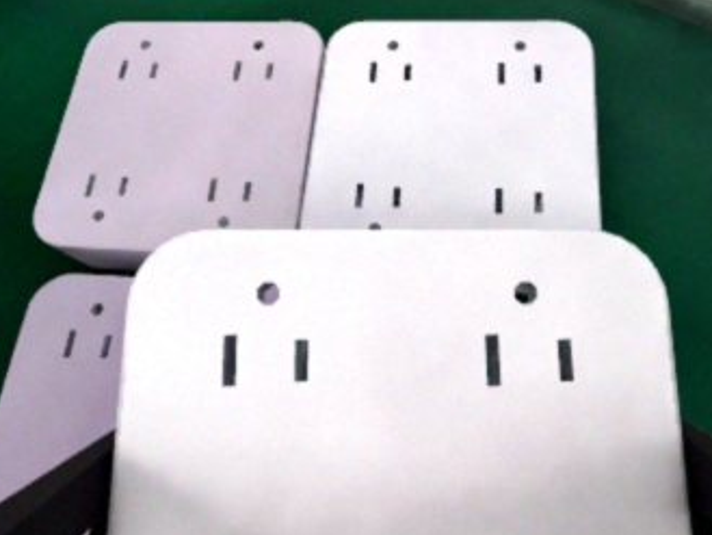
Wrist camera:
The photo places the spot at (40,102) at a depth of 242 mm.
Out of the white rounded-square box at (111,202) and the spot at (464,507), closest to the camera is the spot at (464,507).
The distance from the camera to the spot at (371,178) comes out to 180 mm.
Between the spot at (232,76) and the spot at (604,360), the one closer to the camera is the spot at (604,360).
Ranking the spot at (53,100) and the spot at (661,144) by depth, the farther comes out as the spot at (53,100).
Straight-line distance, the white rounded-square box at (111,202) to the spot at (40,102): 87 mm.
